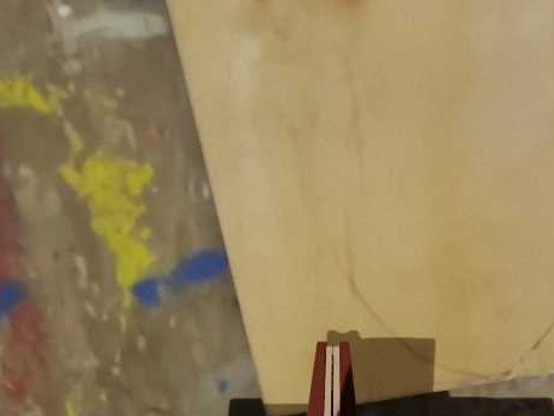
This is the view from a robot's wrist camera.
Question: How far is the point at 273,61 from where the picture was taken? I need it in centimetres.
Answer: roughly 12.0 cm

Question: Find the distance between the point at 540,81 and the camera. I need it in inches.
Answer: roughly 4.0 in

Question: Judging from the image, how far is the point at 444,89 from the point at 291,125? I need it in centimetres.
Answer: roughly 5.7 cm

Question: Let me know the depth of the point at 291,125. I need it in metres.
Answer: roughly 0.119 m

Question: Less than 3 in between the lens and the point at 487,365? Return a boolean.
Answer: false

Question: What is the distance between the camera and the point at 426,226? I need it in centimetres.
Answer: roughly 11.0 cm

